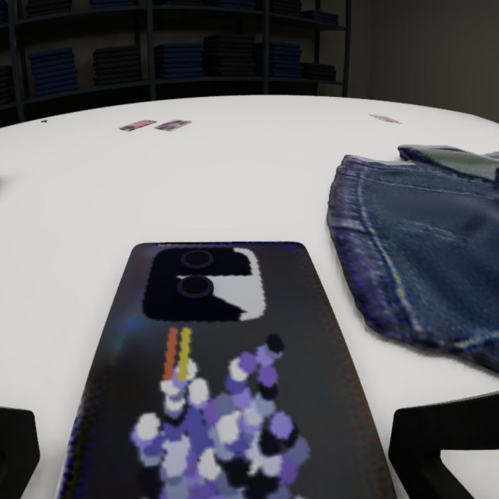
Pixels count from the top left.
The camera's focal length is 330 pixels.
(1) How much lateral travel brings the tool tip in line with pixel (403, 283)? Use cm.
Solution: It comes to 7.7 cm to the right.
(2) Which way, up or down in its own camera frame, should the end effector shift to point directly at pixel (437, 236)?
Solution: Up, toward pixel (437, 236).
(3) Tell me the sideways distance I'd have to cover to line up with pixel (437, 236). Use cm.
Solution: Should be 11.8 cm to the right.
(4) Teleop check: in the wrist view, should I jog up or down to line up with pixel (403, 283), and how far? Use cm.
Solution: Move 3.8 cm up.
